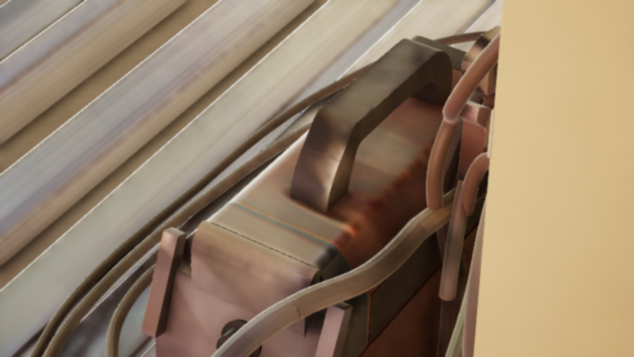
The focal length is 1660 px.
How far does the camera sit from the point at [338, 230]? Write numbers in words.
Nine hundred twenty millimetres

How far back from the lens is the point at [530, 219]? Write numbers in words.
Six hundred seventy-five millimetres

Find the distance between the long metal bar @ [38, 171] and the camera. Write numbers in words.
One thousand two hundred fifty-nine millimetres

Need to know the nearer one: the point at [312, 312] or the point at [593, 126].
The point at [593, 126]

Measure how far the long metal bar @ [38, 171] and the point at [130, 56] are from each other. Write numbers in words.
One hundred ninety-two millimetres

